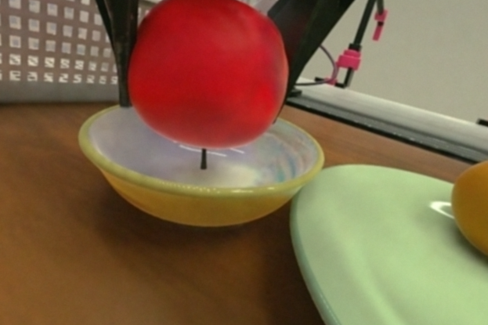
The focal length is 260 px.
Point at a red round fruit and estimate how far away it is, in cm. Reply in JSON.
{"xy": [220, 61], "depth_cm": 9.5}
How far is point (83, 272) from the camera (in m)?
0.090
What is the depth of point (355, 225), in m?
0.130
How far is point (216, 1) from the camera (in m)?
0.101
